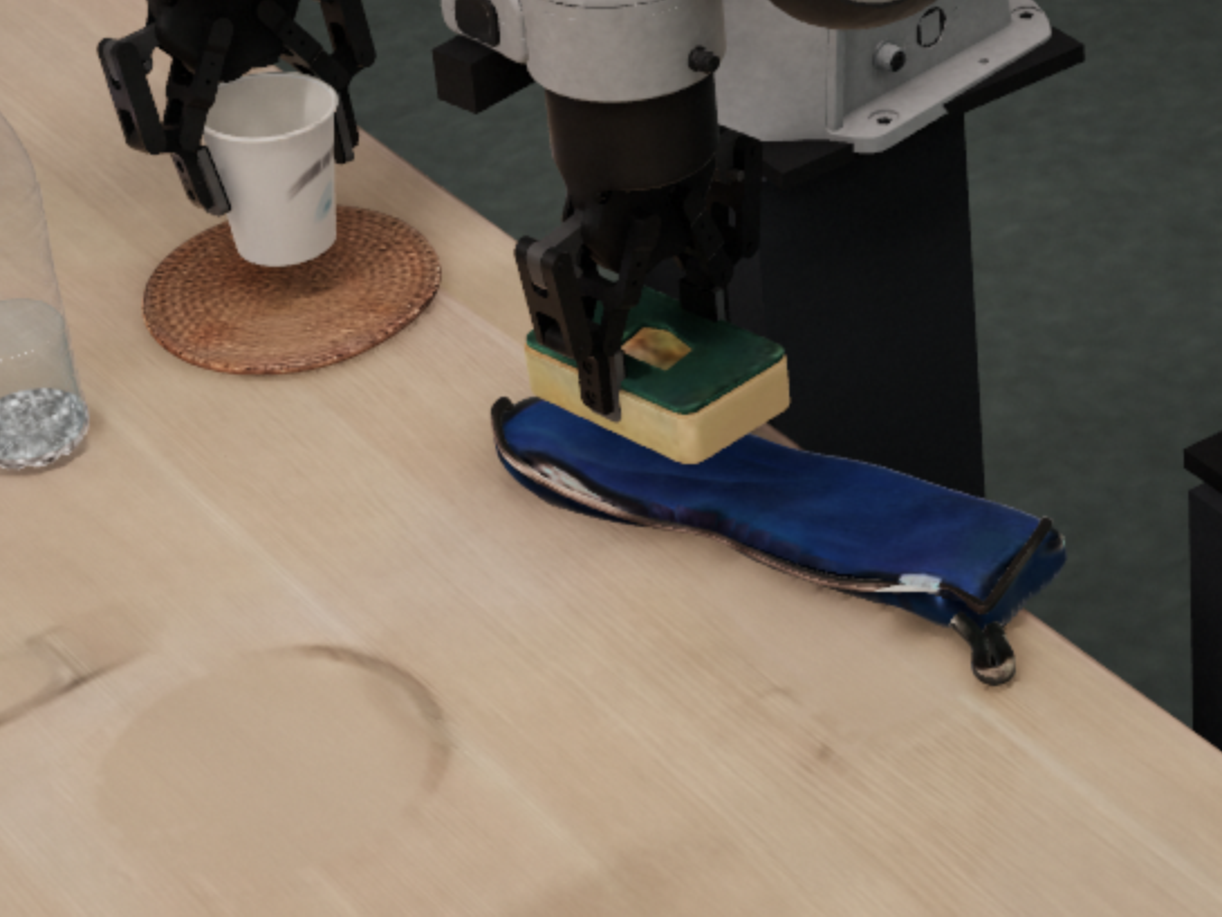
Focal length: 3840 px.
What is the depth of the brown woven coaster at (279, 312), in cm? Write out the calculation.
Physical size ≈ 15.7 cm
Edges: (141, 313), (441, 271)
Apparent size = √((441 − 141)² + (313 − 271)²) = 303 px
Distance from the camera = focal length × physical size / apparent size = 3840 × 15.7 / 303 = 199.0 cm
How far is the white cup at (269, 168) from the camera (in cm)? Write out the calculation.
Physical size ≈ 10.1 cm
Edges: (268, 266), (272, 71)
Apparent size = √((272 − 268)² + (266 − 71)²) = 195 px
Distance from the camera = focal length × physical size / apparent size = 3840 × 10.1 / 195 = 198.9 cm
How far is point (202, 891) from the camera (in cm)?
161.9
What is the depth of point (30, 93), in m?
2.207
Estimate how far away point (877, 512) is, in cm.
176.9
